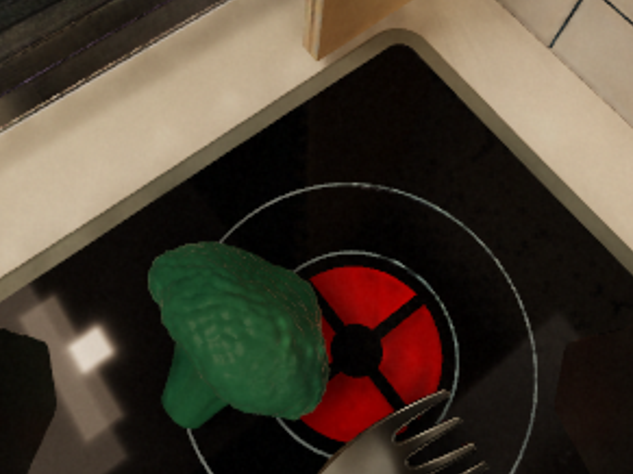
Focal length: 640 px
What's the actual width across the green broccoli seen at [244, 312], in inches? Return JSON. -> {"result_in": 1.5}
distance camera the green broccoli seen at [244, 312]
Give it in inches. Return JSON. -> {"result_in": 6.0}
